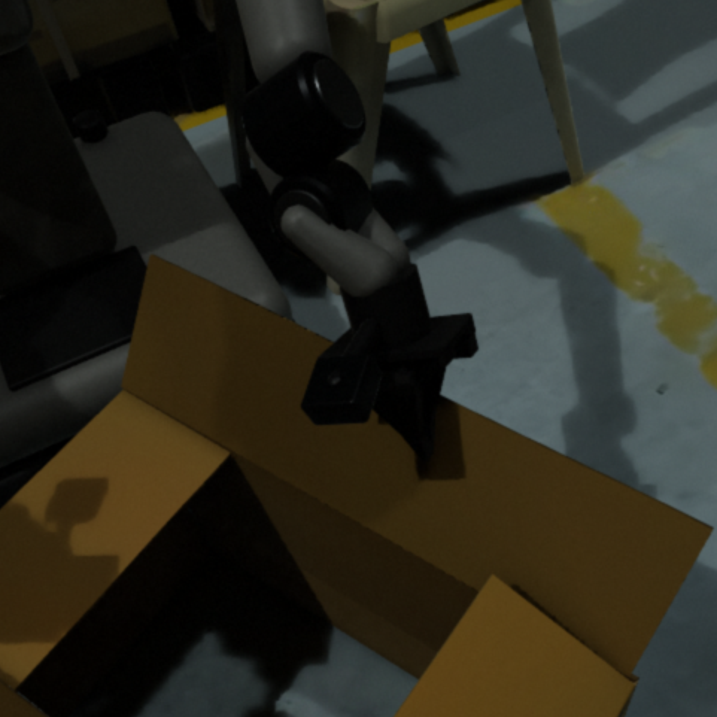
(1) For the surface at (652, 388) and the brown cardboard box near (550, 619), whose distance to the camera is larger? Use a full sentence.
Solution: In terms of distance to the camera, between the surface at (652, 388) and the brown cardboard box near (550, 619) the larger belongs to the surface at (652, 388).
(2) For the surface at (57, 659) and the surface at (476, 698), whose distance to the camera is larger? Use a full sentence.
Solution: In terms of distance to the camera, between the surface at (57, 659) and the surface at (476, 698) the larger belongs to the surface at (57, 659).
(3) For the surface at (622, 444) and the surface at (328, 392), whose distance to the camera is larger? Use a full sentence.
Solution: In terms of distance to the camera, between the surface at (622, 444) and the surface at (328, 392) the larger belongs to the surface at (622, 444).
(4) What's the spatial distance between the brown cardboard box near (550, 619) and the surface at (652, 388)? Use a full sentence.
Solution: A straight line from the brown cardboard box near (550, 619) to the surface at (652, 388) would be 63.3 cm long.
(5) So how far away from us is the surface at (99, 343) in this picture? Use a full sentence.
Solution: From the lens, the surface at (99, 343) is about 107.4 cm away.
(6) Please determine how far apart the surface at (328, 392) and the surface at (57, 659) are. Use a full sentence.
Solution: From the surface at (328, 392) to the surface at (57, 659) it is 56.3 cm.
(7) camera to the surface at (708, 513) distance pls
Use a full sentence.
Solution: The camera is separated from the surface at (708, 513) by 106.4 cm.
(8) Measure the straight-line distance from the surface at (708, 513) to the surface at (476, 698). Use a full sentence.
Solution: The distance of the surface at (708, 513) from the surface at (476, 698) is about 58.2 cm.
